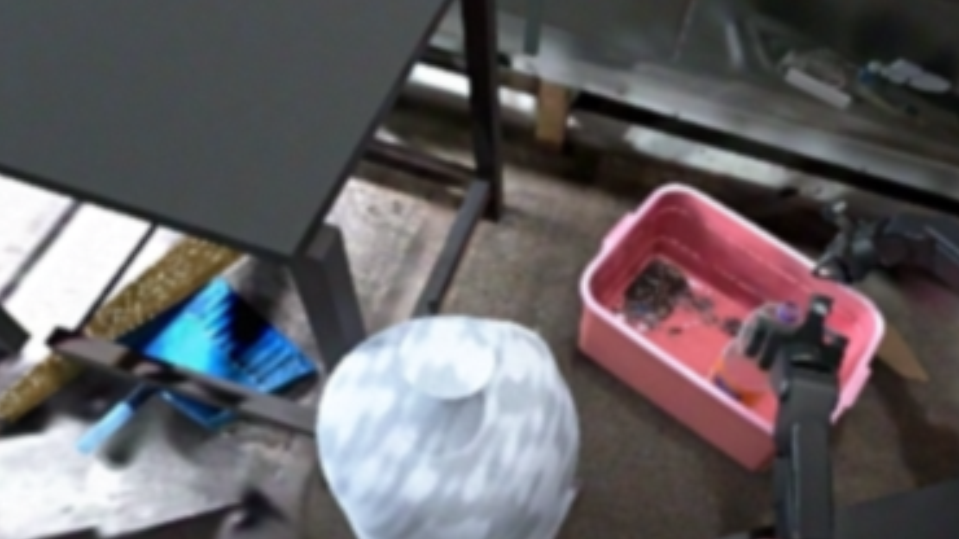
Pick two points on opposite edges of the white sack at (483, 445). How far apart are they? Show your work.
Real size ≈ 27.9 cm
Opposite edges: (347, 513), (572, 401)
Apparent size = √((572 - 347)² + (513 - 401)²) = 251 px
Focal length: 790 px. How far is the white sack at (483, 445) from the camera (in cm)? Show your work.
Depth = focal length · real size / apparent size = 790 · 27.9 / 251 = 87.8 cm
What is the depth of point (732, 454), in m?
1.46
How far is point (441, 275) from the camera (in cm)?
143.8
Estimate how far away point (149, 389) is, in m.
1.35
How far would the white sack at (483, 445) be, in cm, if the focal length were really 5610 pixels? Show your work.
Depth = focal length · real size / apparent size = 5610 · 27.9 / 251 = 623.6 cm
